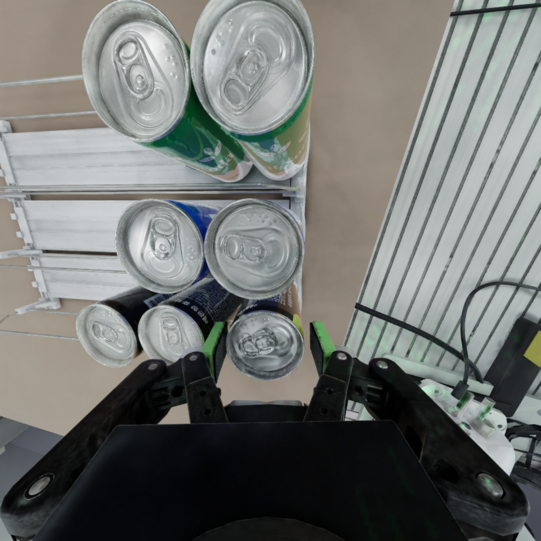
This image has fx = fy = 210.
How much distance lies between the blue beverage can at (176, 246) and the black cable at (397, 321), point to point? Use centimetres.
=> 36.0
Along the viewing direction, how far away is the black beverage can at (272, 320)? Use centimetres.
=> 13.4
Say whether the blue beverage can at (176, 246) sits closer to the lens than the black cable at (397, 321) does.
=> Yes
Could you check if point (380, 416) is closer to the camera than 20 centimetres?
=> Yes
